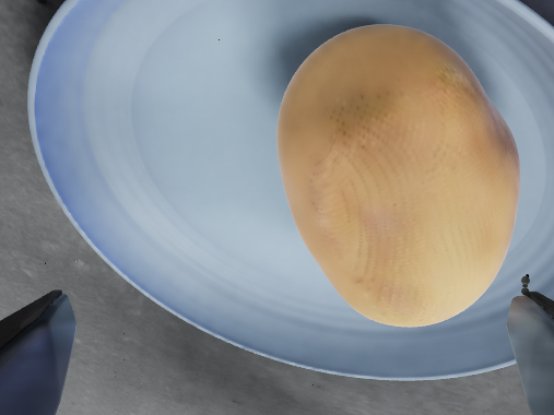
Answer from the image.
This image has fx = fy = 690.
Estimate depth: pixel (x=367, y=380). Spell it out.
Thirty-four centimetres

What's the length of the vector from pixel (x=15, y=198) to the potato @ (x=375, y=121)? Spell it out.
Twenty-one centimetres

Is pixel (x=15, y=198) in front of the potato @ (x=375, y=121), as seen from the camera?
Nope

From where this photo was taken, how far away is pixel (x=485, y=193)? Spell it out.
Seventeen centimetres

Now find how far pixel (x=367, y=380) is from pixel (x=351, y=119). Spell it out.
Twenty-two centimetres

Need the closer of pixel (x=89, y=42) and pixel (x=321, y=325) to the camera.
Pixel (x=89, y=42)

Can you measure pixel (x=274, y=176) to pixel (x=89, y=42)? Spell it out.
Eight centimetres

